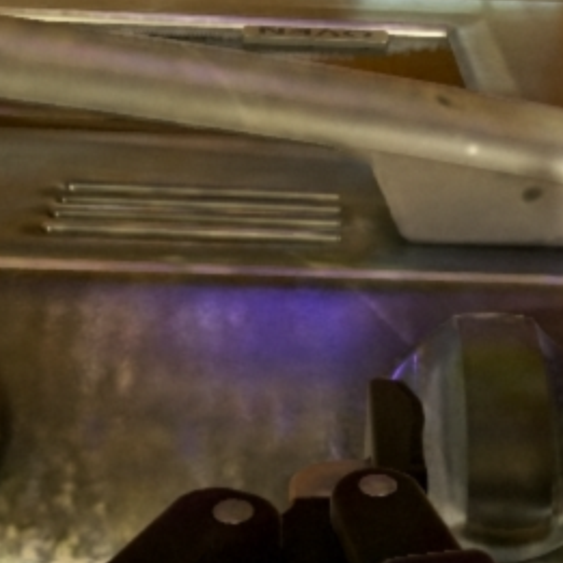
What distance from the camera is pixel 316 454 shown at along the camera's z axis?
0.627 ft

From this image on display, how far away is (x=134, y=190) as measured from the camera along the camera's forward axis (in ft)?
0.90

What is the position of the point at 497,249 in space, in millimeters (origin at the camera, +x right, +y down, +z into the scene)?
(54, -8, 245)

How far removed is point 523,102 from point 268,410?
102 mm

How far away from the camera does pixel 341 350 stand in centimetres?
20.2

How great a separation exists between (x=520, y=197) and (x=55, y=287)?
0.11 m

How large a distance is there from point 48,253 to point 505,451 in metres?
0.12

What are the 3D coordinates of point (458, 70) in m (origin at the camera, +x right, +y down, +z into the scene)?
(0.069, -0.082, 0.388)

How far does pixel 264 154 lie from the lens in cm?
29.6

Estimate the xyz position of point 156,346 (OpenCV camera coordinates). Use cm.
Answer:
(-2.6, 1.4, 20.3)

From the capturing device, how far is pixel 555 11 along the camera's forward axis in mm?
453

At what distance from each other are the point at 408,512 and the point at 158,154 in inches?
7.77

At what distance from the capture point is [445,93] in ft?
0.78

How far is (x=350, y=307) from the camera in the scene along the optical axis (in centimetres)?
20.7

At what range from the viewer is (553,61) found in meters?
0.39

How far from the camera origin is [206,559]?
106mm
